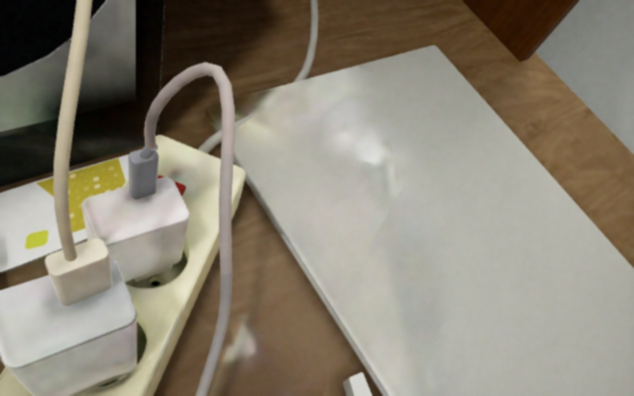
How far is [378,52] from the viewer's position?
0.42m

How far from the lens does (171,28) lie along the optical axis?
0.36 meters

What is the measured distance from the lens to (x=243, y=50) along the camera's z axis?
0.37 meters

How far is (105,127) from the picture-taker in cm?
26.8

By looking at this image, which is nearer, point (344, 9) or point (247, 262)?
point (247, 262)

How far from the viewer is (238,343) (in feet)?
0.84

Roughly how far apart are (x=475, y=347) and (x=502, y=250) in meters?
0.08

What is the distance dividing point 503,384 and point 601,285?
125 mm

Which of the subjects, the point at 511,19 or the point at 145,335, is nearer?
the point at 145,335

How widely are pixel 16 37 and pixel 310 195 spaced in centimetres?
17.6

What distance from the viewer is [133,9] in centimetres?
21.1

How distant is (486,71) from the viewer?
45.7cm

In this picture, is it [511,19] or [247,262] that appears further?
[511,19]

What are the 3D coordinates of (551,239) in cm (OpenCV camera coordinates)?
(17.3, 3.0, 35.7)

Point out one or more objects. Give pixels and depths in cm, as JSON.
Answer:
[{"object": "tall white charger", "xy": [64, 347], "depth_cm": 13.7}, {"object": "short white charger", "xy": [145, 217], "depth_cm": 18.8}, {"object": "pale lilac cord", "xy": [226, 160], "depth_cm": 13.1}, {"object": "cream usb cable", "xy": [59, 185], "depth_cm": 10.7}]

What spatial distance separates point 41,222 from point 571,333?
0.33 metres

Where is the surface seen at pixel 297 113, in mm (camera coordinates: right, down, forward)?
(-14, -60, 344)

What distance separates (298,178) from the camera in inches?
12.37
